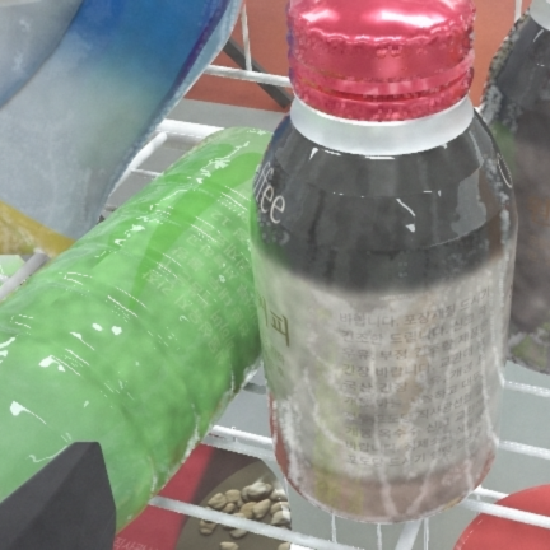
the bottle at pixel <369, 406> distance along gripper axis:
0.080 m.
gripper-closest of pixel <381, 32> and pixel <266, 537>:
Pixel <381, 32>.
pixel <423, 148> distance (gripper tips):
0.092 m.
